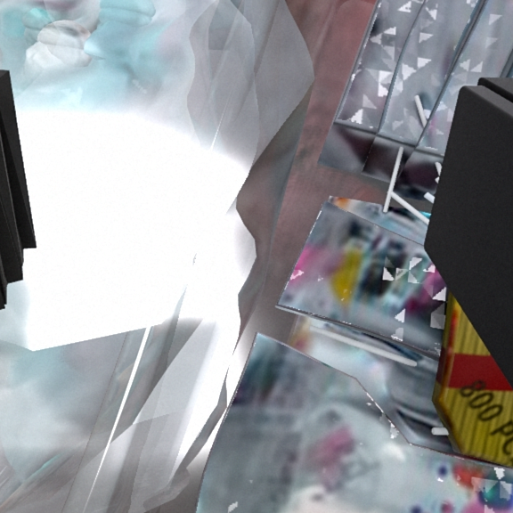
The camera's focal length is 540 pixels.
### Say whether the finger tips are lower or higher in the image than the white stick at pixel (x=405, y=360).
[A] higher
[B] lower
[A] higher

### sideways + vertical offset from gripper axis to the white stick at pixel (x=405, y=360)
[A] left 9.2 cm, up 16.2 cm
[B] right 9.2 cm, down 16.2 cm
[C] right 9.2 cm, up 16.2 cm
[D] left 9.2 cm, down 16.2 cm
[B] right 9.2 cm, down 16.2 cm

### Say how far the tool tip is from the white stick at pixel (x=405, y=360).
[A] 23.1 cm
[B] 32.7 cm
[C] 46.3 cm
[A] 23.1 cm

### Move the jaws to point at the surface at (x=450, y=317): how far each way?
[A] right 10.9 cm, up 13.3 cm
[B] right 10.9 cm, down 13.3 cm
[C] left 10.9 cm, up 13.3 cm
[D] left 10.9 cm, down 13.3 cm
[B] right 10.9 cm, down 13.3 cm

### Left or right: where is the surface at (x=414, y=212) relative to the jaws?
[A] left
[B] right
[B] right

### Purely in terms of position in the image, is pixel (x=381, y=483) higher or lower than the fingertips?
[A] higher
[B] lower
[B] lower

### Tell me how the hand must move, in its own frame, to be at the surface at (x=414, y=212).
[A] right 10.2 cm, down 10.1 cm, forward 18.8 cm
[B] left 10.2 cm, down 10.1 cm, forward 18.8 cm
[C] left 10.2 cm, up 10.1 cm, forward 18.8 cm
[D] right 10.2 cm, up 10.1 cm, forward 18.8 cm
[A] right 10.2 cm, down 10.1 cm, forward 18.8 cm

